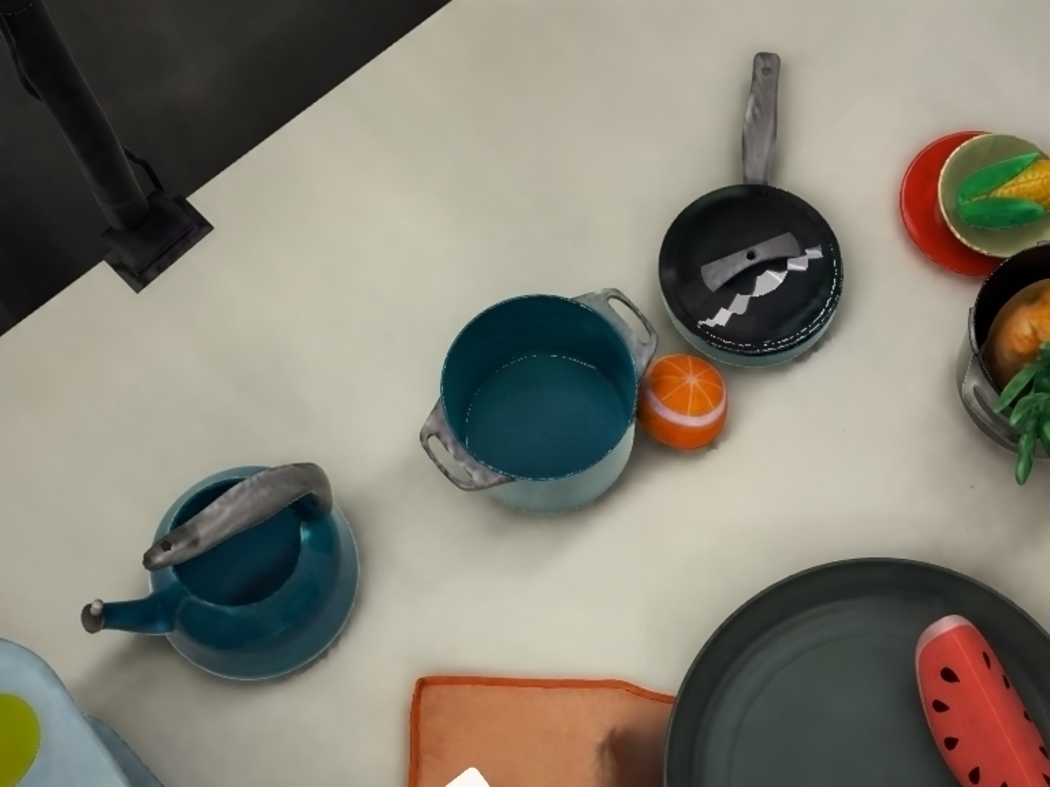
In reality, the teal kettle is 0.12 meters wide.
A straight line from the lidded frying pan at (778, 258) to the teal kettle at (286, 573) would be 0.35 meters long.
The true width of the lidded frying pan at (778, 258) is 0.11 meters.
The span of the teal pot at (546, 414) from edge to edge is 0.12 meters.
